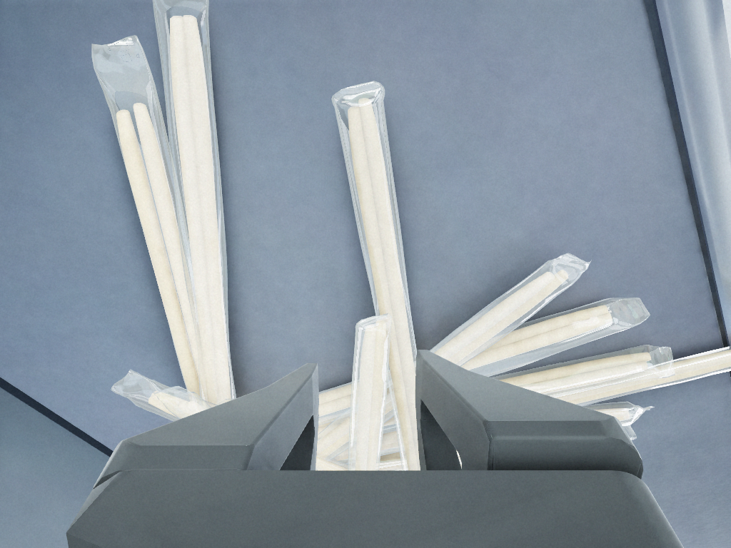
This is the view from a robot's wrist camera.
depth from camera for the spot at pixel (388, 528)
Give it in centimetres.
7.6 cm
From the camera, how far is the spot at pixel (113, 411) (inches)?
12.6 in
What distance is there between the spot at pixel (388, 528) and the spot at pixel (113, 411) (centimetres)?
27.8 cm
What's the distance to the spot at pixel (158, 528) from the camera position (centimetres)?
7.6 cm
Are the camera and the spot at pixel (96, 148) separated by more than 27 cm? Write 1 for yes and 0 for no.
0
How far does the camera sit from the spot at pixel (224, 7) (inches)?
7.1 in
